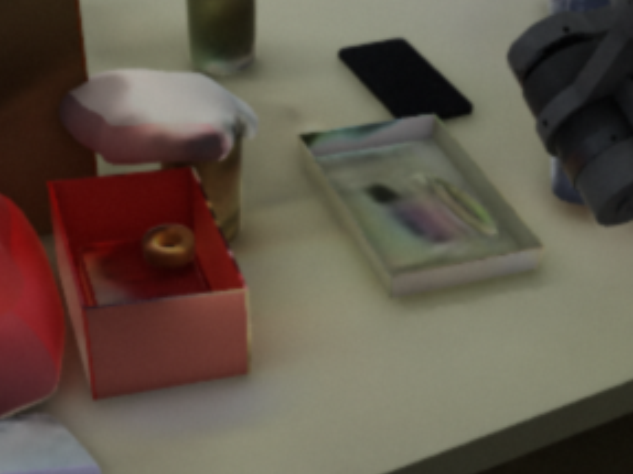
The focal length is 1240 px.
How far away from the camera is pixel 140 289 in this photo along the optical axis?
964 mm

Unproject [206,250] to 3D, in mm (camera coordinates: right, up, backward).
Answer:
(-88, -10, -1027)

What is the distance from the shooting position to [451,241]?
1093mm

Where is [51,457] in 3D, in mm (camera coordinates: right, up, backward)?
(-176, -148, -869)

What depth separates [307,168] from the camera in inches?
46.58

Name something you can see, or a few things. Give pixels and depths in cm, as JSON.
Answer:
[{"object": "red open box", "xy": [199, 340], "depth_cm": 92.8}, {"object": "white draped covering", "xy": [177, 128], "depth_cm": 98.8}, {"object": "dark olive jar", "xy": [223, 3], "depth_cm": 127.7}, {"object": "shallow rectangular tray", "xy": [391, 243], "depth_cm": 109.0}]

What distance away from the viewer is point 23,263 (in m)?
0.946

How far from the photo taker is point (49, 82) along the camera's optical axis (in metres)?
1.016

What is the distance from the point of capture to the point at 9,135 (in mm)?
1030

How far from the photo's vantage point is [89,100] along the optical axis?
1.009m

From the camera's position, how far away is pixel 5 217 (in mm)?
976
